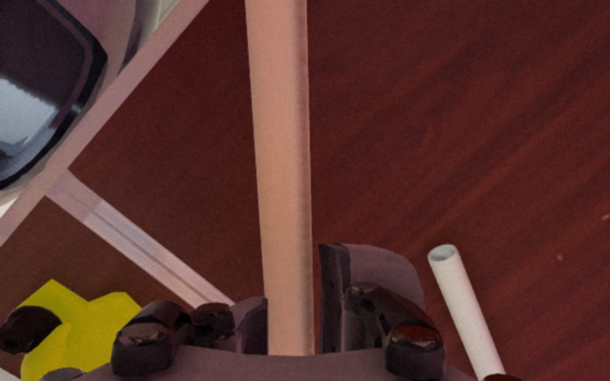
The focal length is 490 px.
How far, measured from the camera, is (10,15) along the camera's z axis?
2.011 ft

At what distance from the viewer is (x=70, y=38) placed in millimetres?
623

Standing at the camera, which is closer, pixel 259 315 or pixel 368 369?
pixel 368 369

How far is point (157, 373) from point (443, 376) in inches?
1.76

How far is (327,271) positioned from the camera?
0.450 feet

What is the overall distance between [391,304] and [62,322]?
0.743ft

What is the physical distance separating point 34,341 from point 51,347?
0.01 metres

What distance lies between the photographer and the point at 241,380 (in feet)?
0.24

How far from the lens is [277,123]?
127 mm

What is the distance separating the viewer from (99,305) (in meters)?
0.26

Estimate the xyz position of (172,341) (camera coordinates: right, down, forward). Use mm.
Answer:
(-22, 25, 80)

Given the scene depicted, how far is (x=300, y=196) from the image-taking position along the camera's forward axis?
0.447 feet

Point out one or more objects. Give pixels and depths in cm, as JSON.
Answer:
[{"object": "copper-orange pipe", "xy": [281, 228], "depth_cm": 13.8}]

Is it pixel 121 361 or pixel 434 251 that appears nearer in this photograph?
pixel 121 361

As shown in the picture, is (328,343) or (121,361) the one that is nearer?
(121,361)

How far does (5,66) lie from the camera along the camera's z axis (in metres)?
0.64

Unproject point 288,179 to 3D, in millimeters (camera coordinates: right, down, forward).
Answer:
(-5, -3, 133)

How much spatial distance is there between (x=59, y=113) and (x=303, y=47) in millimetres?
585
